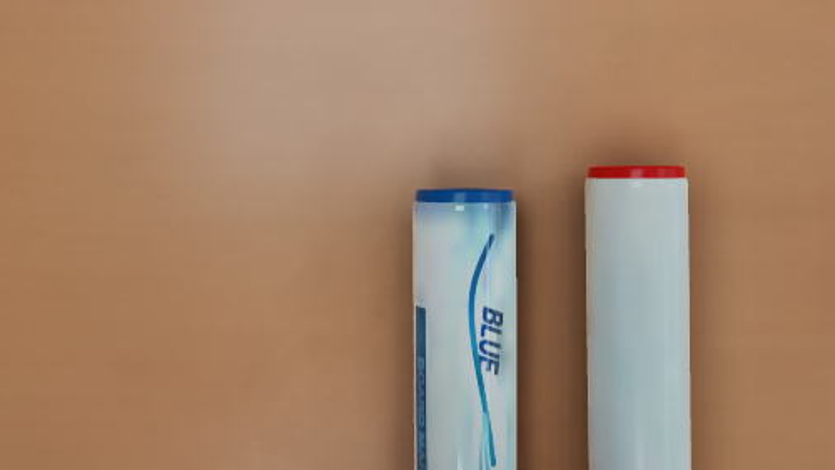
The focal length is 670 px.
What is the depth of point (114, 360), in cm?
13.1
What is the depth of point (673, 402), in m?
0.11
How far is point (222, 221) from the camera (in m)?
0.13
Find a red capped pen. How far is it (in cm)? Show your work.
Pixel: (657, 285)
Endpoints: (588, 397), (689, 396)
Span in the image = √((689 - 588)² + (397 - 396)²) = 101 px
True span ≈ 1.7 cm
Depth = focal length · true span / span in the image = 670 · 1.7 / 101 = 11.3 cm
